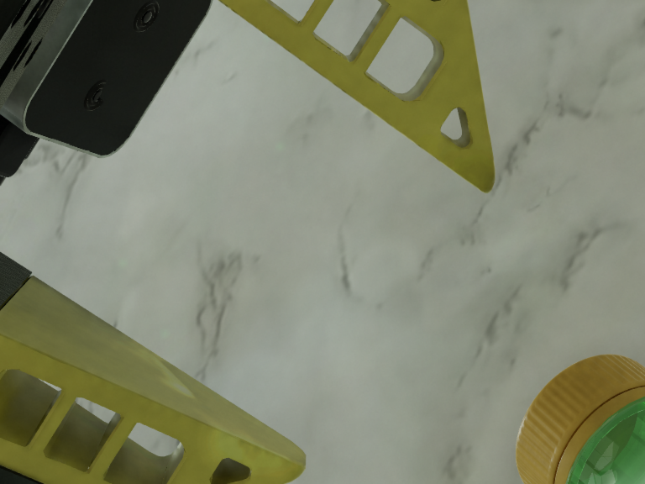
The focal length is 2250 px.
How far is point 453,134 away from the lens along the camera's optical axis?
49.8cm

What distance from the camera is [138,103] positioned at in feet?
1.47

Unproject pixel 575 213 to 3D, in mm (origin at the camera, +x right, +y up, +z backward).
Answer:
(52, 6, -463)

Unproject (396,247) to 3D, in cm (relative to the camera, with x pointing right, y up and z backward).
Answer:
(1.6, -0.1, -49.3)

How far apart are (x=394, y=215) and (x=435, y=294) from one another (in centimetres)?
2.7

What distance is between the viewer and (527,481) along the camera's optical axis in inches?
15.29

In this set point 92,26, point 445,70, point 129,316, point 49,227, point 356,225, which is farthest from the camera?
point 49,227

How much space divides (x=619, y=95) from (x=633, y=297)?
0.165 ft

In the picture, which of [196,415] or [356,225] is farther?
[356,225]

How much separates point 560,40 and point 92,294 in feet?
0.46

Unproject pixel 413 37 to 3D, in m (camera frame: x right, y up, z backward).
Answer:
(0.021, 0.048, -0.522)

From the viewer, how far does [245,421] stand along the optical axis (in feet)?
1.23

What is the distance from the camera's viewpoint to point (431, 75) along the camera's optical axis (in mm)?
357

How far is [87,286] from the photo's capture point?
558mm

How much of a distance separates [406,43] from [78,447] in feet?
0.61

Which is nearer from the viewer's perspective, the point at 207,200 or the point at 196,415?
the point at 196,415

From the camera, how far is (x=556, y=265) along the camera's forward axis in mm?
460

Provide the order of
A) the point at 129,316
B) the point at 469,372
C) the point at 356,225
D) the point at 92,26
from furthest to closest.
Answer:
the point at 129,316 > the point at 356,225 > the point at 469,372 > the point at 92,26

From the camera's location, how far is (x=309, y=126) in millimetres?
532

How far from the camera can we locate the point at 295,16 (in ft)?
1.82

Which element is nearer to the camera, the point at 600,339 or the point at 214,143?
the point at 600,339

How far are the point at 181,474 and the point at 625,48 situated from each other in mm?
165

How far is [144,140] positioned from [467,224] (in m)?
0.12
